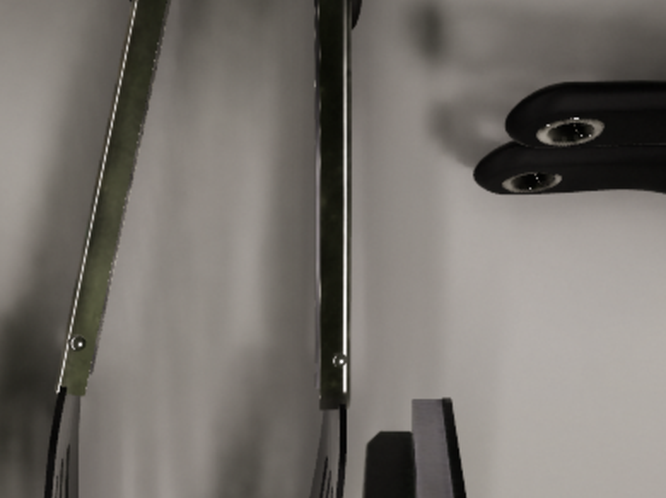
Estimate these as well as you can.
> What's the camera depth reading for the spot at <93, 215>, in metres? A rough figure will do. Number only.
0.24
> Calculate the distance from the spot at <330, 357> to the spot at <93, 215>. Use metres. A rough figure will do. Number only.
0.07
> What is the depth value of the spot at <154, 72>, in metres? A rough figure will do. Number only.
0.24
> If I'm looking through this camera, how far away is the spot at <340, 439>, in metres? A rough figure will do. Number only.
0.25
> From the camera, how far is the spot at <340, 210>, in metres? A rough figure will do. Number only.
0.24
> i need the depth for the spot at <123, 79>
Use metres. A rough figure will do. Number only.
0.23
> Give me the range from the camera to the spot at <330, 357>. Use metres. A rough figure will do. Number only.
0.25
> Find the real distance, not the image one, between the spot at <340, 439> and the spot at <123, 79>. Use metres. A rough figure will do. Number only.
0.10
